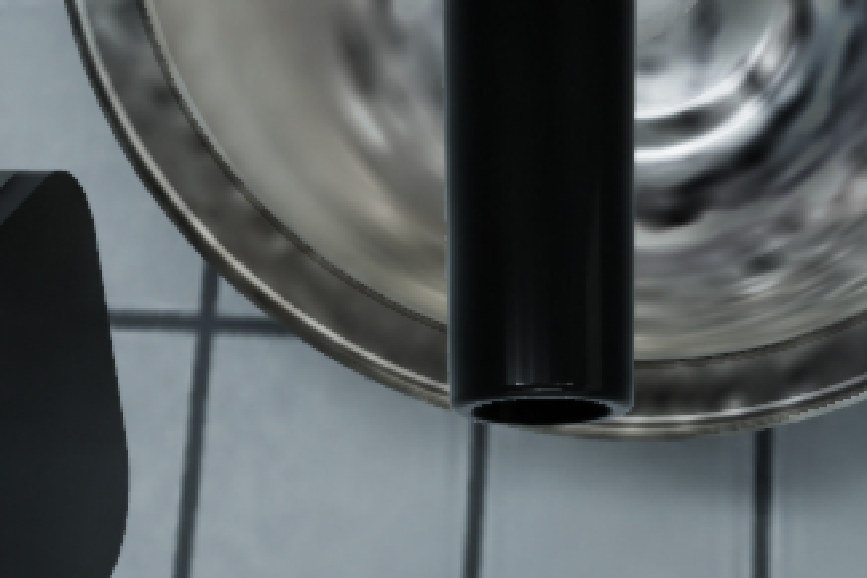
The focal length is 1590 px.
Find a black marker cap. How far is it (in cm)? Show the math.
Position in the image: (568, 266)
Edge pixels: (444, 129), (634, 129)
Size in pixels = 634 − 444 = 190 px
Actual size ≈ 1.4 cm
Depth = focal length × actual size ÷ size in pixels = 1590 × 1.4 ÷ 190 = 11.7 cm
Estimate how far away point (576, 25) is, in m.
0.12
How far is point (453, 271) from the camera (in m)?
0.12
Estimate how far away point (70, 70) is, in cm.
22.4
